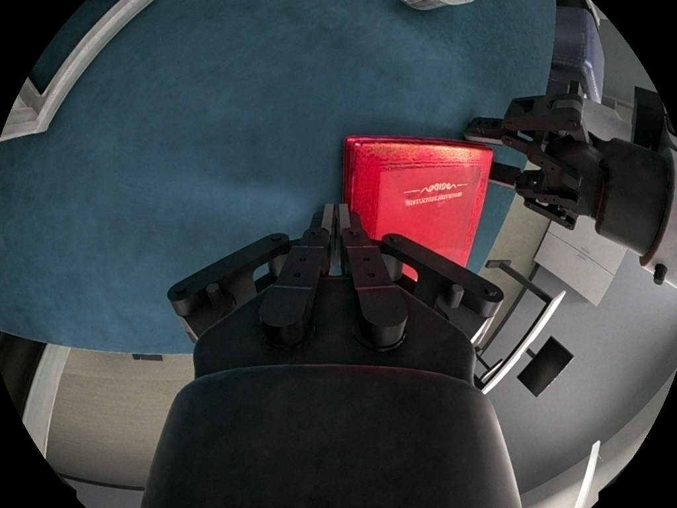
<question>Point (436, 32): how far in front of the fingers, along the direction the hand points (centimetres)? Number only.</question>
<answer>5.1</answer>
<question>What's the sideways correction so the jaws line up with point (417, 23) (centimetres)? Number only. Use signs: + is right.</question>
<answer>+5.7</answer>
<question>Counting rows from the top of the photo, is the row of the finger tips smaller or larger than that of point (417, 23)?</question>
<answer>larger</answer>
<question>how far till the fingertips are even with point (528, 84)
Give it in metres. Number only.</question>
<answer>0.124</answer>
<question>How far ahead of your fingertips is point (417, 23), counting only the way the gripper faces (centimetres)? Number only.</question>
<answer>4.3</answer>
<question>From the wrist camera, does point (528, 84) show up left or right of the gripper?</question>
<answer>right</answer>
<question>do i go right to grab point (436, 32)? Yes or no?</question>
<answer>yes</answer>
